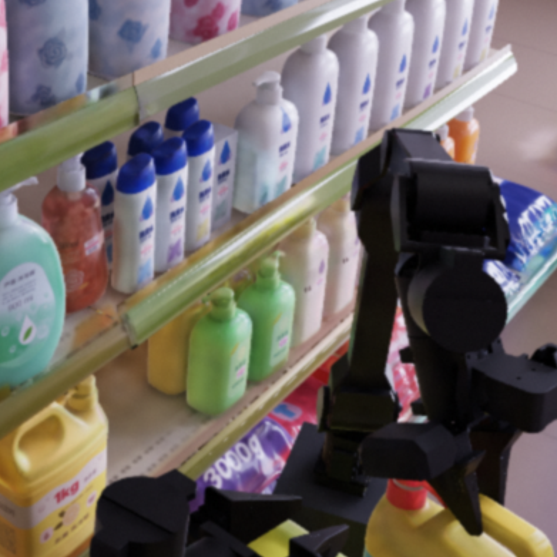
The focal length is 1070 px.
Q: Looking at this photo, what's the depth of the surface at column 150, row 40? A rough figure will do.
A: 1.1 m
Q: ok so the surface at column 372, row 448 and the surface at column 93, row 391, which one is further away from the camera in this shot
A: the surface at column 93, row 391
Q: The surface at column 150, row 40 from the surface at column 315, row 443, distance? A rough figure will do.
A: 0.5 m
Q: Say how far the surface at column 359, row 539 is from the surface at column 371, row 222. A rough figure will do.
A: 0.4 m
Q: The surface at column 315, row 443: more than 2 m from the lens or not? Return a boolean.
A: false
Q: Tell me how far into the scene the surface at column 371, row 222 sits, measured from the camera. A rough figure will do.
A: 1.0 m
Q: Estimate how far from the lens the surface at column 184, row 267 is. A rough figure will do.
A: 1.3 m
